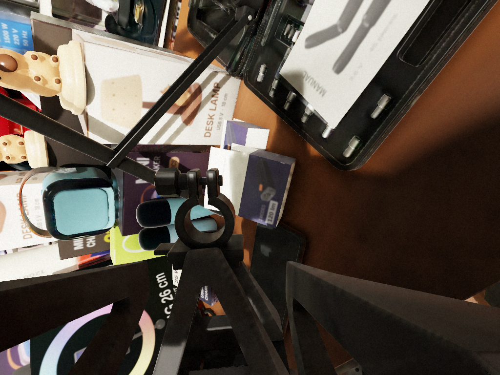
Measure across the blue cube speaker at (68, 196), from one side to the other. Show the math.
Physical size ≈ 9.8 cm
Opposite edges: (68, 167), (68, 240)
Size in the image = 240 − 167 = 73 px
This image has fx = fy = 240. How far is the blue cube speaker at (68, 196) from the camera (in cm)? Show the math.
Distance = focal length × physical size ÷ size in the image = 240 × 9.8 ÷ 73 = 32.2 cm
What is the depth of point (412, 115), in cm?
18.4
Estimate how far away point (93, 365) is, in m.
0.065
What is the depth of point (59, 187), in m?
0.301
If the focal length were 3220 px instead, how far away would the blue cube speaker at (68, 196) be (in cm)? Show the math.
Distance = focal length × physical size ÷ size in the image = 3220 × 9.8 ÷ 73 = 432.3 cm
